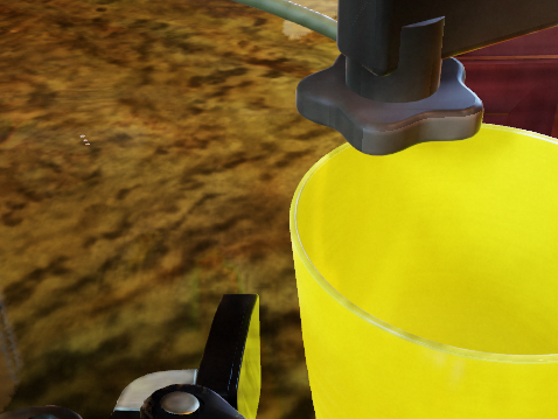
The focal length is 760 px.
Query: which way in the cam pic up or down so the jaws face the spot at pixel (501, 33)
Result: Up, in the image.
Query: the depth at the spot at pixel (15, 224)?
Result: Looks like 287 mm.
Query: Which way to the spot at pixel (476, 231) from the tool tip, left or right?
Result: Hmm, right.
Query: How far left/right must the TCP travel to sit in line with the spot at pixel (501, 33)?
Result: 12 mm to the right or so.
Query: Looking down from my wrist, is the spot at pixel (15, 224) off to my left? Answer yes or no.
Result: yes
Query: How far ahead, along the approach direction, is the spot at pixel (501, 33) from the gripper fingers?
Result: I'd say 27 mm.
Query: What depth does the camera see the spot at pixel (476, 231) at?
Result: 194 mm from the camera.
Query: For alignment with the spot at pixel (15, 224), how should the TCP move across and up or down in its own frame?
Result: Go 144 mm to the left and 22 mm down.
